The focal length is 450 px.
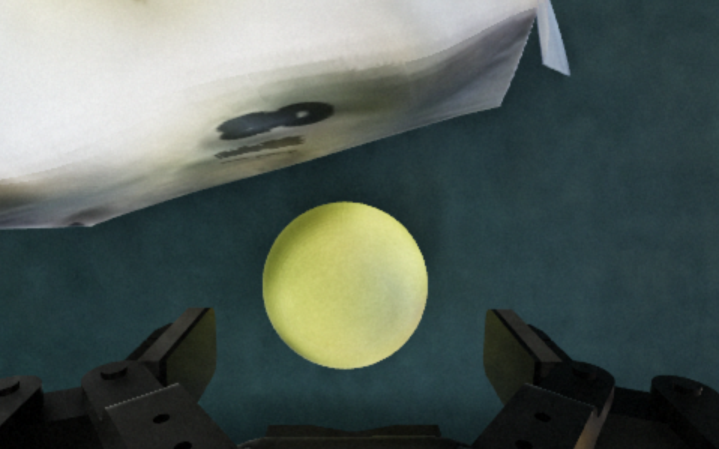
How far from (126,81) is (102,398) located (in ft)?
0.233

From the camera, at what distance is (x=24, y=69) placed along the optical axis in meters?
0.106

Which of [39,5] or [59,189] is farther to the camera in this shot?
[59,189]

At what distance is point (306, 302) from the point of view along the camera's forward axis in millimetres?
154

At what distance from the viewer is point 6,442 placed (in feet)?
0.260

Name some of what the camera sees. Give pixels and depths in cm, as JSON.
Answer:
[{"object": "yellow ball", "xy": [344, 272], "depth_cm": 15.2}]

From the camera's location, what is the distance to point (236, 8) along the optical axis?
10.5 cm

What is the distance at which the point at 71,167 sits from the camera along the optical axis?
4.78 inches

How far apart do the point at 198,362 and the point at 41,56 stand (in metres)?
0.086

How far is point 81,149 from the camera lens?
0.384 feet

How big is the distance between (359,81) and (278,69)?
22 millimetres

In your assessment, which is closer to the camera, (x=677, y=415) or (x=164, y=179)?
(x=677, y=415)

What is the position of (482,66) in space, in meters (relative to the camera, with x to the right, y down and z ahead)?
(0.039, -0.050, 0.142)

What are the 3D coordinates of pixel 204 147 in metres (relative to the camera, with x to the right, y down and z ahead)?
(-0.050, -0.025, 0.145)

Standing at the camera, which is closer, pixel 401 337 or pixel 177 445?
pixel 177 445

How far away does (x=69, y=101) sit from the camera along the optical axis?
10.8cm

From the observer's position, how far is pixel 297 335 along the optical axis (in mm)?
160

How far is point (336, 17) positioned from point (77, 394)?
0.102m
